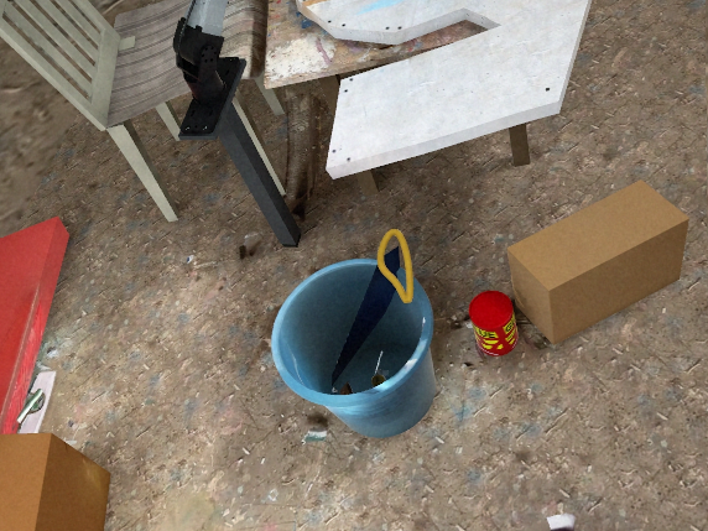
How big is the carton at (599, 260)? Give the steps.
Physical span ≈ 37.8 cm
Edge pixels: (516, 304), (686, 215)
Apparent span = √((686 - 516)² + (304 - 215)²) = 192 px
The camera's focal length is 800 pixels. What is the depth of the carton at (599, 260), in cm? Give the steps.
Distance from the camera = focal length · physical span / apparent span = 800 · 37.8 / 192 = 157.5 cm
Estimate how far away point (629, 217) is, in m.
1.536
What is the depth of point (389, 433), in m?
1.633
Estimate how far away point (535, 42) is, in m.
1.453
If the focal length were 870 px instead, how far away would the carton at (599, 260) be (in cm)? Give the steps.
Distance from the camera = focal length · physical span / apparent span = 870 · 37.8 / 192 = 171.3 cm
